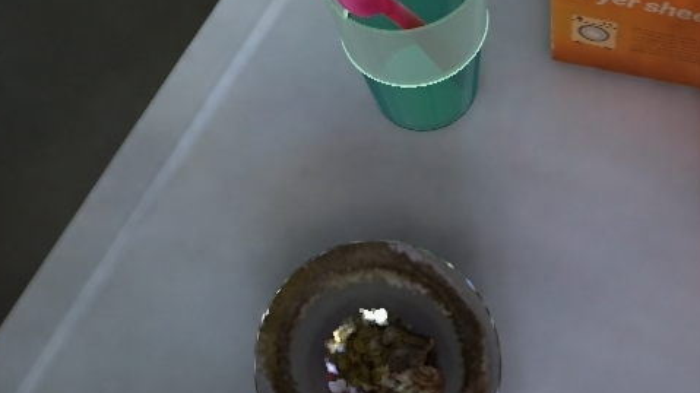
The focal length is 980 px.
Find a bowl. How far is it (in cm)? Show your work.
Position in the image: (472, 345)
Edges: (254, 355), (501, 355)
Apparent size = 501 - 254 = 247 px
Real size ≈ 12.5 cm
Depth = focal length · real size / apparent size = 980 · 12.5 / 247 = 49.6 cm
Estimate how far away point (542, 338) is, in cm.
52.9
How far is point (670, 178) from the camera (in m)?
0.551
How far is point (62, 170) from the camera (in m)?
1.714
